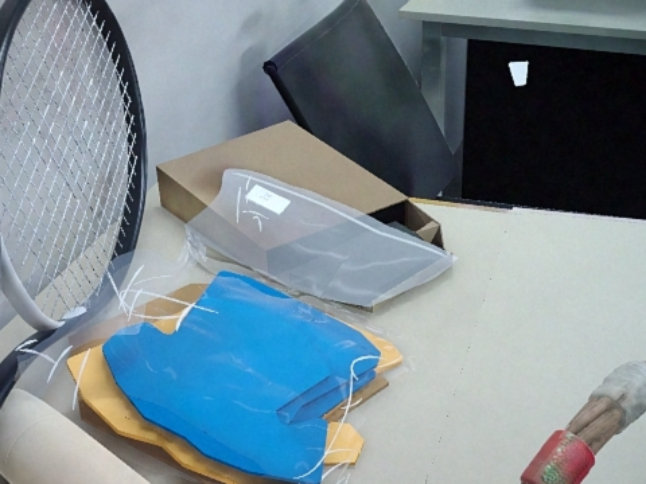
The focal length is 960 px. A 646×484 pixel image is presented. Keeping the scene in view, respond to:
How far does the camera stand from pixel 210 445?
66.1 cm

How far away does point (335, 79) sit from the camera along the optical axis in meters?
1.381

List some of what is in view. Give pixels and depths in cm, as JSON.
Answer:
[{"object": "frosted plastic bag", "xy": [304, 249], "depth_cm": 85.8}]

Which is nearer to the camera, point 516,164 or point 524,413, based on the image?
point 524,413

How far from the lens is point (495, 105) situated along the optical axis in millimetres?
2251

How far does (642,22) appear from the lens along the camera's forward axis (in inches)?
65.27

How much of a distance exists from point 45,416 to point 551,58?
1.738 m

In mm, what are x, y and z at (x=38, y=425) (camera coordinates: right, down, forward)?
(-191, 123, 644)

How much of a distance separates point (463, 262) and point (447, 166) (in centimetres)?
81.3

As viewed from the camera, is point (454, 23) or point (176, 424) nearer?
point (176, 424)

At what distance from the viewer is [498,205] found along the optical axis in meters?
1.672

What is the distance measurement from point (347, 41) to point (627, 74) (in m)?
0.920

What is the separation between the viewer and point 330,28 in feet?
4.612

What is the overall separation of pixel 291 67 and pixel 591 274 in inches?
21.56

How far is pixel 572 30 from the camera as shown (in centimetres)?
166.4

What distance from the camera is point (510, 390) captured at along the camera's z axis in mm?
749

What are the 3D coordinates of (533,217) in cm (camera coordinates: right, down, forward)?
(21.6, -2.5, 98.9)

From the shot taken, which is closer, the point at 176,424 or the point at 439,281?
the point at 176,424
